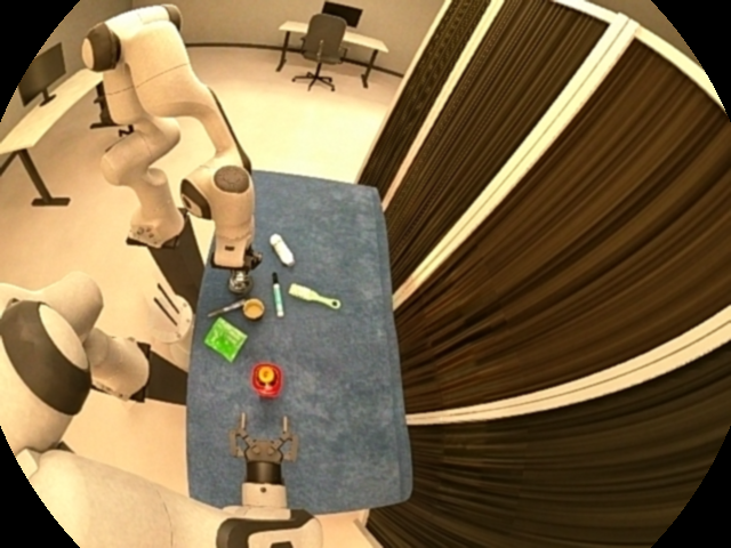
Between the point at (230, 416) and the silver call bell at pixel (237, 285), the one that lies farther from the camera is the silver call bell at pixel (237, 285).
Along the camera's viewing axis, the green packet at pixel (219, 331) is sixty-nine centimetres out.
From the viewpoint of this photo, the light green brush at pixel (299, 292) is eighty-one centimetres away.
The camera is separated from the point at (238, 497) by forty-eight centimetres.
